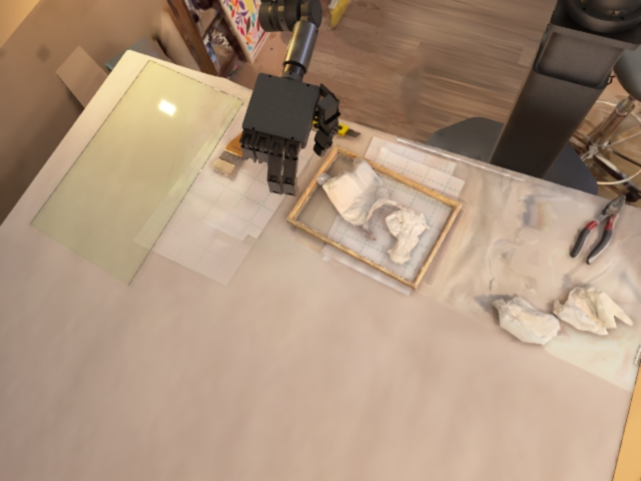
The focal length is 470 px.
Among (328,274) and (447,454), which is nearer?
(447,454)

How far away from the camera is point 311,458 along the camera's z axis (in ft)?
2.832

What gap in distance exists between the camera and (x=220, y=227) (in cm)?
105.2

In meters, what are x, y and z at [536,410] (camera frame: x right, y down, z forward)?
(0.392, 0.308, 0.855)

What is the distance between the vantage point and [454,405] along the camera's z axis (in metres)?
0.872

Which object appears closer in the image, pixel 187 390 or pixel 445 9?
pixel 187 390

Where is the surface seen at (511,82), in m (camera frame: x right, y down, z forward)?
(0.884, -0.731, 2.182)

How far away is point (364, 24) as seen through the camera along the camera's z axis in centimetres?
239.8

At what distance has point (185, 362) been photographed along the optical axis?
951 millimetres

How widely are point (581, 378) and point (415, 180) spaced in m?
0.504

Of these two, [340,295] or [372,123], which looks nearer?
[340,295]

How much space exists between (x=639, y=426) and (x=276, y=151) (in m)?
0.811

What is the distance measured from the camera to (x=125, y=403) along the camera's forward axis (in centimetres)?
93.3

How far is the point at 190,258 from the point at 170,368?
23.5 centimetres

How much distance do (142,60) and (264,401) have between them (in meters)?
0.940

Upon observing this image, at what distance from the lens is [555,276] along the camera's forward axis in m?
0.941

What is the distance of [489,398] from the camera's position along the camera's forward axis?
2.856ft
